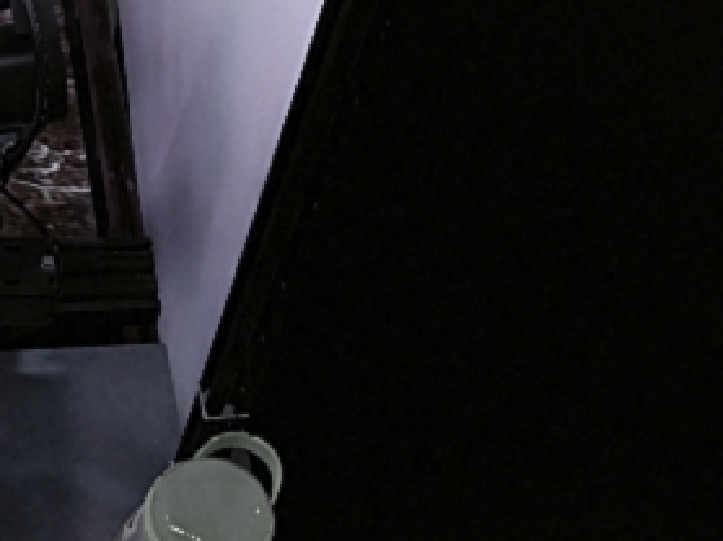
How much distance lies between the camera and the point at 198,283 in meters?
0.806

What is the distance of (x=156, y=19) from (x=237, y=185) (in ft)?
1.193

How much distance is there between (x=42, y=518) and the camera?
0.786 m

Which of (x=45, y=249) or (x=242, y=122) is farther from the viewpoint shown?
(x=45, y=249)

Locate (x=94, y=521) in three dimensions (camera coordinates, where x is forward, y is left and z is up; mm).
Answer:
(799, 221, -208)

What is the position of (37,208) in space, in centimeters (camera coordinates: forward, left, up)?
(98.6, 32.9, 6.4)

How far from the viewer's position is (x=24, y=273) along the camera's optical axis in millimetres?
911

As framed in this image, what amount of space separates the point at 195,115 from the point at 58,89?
0.729ft

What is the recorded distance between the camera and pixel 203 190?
786 millimetres

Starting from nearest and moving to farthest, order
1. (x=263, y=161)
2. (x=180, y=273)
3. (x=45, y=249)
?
(x=263, y=161) < (x=180, y=273) < (x=45, y=249)

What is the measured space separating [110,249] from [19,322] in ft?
0.460

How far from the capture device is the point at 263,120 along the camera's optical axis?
2.073ft

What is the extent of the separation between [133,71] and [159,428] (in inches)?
18.14

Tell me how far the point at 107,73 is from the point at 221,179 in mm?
536

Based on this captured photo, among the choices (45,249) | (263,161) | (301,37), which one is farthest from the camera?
(45,249)

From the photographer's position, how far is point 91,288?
0.945m

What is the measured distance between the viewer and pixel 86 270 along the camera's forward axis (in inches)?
37.68

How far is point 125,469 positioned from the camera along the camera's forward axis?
83.7 cm

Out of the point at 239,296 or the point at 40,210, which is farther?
the point at 40,210

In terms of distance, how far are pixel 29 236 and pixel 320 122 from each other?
0.555 meters

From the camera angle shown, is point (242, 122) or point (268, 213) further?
point (242, 122)

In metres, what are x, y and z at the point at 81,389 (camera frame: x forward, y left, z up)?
(0.875, 0.253, -0.108)

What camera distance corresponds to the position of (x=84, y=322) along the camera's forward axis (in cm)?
94.2
